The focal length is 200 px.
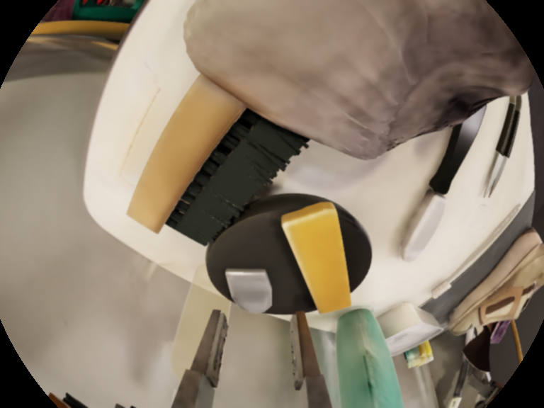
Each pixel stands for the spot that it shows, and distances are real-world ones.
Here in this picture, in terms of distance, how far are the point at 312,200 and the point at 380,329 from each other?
203 mm

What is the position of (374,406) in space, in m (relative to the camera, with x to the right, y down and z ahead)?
(0.093, 0.185, 0.102)

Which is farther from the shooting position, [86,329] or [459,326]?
[459,326]

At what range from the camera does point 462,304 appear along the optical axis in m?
0.232

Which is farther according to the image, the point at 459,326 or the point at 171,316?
the point at 459,326

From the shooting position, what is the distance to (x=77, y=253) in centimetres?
11.6

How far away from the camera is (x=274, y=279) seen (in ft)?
0.361

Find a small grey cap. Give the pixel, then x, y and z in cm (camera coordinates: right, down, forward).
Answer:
[251, 299], at (-1.3, 5.9, 11.7)

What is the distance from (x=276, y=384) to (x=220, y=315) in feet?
0.460

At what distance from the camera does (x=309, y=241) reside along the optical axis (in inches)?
3.39

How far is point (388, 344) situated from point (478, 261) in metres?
0.195

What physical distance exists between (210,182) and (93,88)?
18.34 inches

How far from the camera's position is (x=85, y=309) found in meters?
0.094

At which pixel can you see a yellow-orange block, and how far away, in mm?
(331, 283), 103 mm

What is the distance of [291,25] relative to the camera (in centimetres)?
2.6

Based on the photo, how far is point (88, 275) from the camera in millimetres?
114

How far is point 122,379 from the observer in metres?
0.078

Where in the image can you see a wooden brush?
(234, 155)

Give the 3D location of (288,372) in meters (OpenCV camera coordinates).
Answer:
(0.018, 0.183, 0.168)

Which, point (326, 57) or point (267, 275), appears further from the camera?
point (267, 275)
